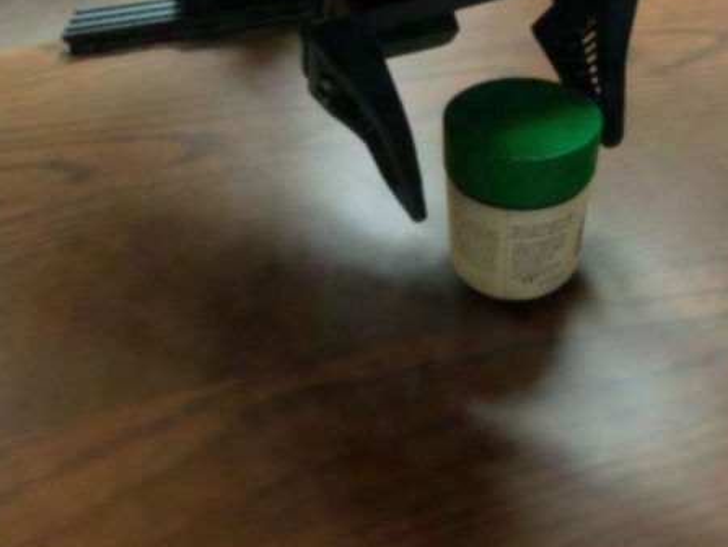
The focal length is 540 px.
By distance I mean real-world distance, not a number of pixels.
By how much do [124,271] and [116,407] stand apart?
3.43 inches

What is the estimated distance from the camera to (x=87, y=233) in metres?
0.345

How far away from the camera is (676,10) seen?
437 millimetres

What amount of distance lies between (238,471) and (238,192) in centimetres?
18.0

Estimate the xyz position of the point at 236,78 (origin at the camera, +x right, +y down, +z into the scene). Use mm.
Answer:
(-95, -162, 456)

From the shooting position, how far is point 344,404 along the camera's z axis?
236 millimetres

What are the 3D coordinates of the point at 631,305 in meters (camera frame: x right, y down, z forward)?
(0.131, 0.015, 0.240)

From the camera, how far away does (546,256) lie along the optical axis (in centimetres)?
22.7

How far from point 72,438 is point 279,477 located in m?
0.092

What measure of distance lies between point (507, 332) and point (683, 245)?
0.111 meters

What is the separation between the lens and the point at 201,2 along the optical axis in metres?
0.532

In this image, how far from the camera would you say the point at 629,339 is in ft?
0.747

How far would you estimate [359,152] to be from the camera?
0.360 metres

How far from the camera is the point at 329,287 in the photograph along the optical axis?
0.927 ft
